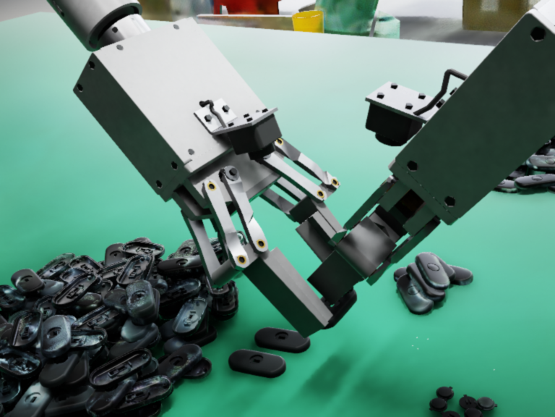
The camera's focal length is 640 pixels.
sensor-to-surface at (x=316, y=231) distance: 44 cm.
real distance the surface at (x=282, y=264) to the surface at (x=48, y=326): 19 cm.
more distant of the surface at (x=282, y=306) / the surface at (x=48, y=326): The surface at (x=48, y=326).
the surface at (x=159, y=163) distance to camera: 39 cm.
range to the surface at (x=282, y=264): 39 cm.
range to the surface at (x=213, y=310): 53 cm.
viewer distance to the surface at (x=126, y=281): 53 cm.
